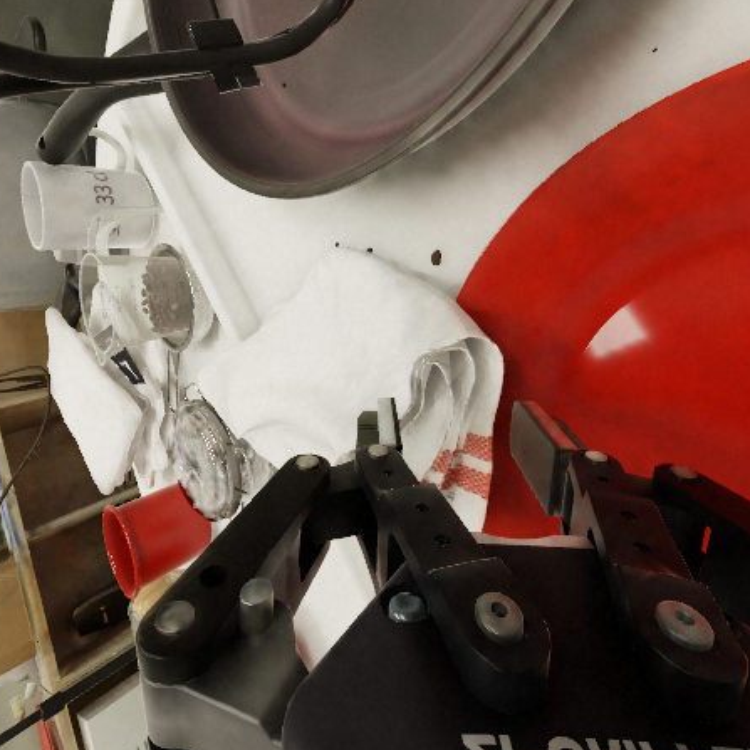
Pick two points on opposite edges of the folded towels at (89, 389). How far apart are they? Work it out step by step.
Physical size ≈ 19.1 cm
Opposite edges: (49, 308), (127, 465)
Apparent size = √((127 − 49)² + (465 − 308)²) = 175 px
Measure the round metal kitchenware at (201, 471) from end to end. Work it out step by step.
Physical size ≈ 9.6 cm
Opposite edges: (184, 404), (214, 521)
Apparent size = √((214 − 184)² + (521 − 404)²) = 121 px
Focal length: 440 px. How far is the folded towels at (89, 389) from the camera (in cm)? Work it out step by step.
Distance = focal length × physical size ÷ apparent size = 440 × 19.1 ÷ 175 = 48.0 cm
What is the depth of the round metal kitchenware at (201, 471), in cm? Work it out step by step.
Distance = focal length × physical size ÷ apparent size = 440 × 9.6 ÷ 121 = 34.9 cm
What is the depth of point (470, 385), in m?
0.167
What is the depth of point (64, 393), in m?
0.527
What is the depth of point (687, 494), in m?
0.103
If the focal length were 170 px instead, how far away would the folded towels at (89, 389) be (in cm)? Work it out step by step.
Distance = focal length × physical size ÷ apparent size = 170 × 19.1 ÷ 175 = 18.6 cm
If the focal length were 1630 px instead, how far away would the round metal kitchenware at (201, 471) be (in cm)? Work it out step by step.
Distance = focal length × physical size ÷ apparent size = 1630 × 9.6 ÷ 121 = 129.3 cm
